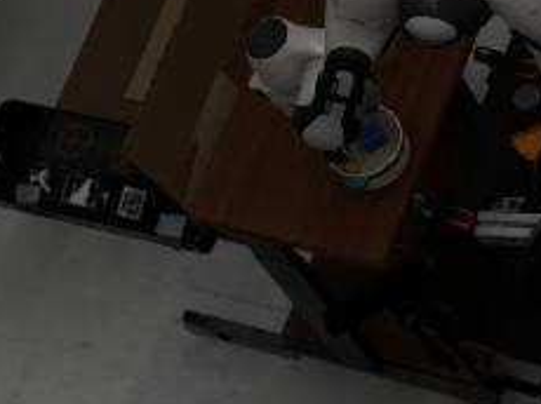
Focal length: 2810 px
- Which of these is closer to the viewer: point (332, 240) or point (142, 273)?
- Point (332, 240)
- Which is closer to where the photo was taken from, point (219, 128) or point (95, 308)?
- Point (219, 128)
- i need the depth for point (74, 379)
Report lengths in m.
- Roughly 5.26 m
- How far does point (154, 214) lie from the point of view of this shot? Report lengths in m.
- Roughly 4.54 m
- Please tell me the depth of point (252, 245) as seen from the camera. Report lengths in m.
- Roughly 4.57 m
